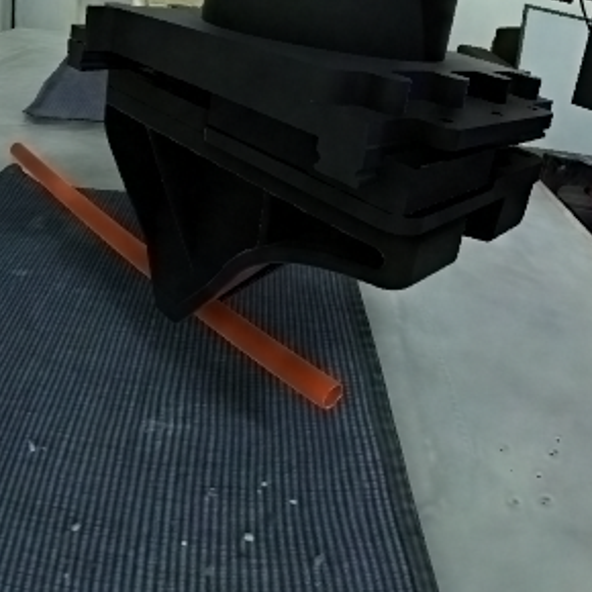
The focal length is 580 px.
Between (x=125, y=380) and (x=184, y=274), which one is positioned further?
(x=125, y=380)

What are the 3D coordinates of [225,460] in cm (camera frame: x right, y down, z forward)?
(-2.5, 5.7, 19.4)

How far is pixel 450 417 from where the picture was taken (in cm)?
22.5

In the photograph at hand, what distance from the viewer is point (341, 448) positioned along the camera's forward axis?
20.4 centimetres

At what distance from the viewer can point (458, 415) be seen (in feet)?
0.741

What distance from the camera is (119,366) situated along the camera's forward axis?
227 millimetres

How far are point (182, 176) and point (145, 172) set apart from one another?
23mm

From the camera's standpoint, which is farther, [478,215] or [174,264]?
[174,264]

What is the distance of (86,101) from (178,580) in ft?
1.596

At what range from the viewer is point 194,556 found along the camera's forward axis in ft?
0.528

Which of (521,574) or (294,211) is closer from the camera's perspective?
(294,211)

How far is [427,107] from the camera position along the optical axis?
9.3cm

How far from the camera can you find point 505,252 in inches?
13.86

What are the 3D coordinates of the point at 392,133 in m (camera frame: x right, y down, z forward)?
(0.014, -0.024, 0.082)

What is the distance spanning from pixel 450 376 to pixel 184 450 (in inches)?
4.65

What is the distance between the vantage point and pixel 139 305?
0.861 feet

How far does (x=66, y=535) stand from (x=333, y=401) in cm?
9.2
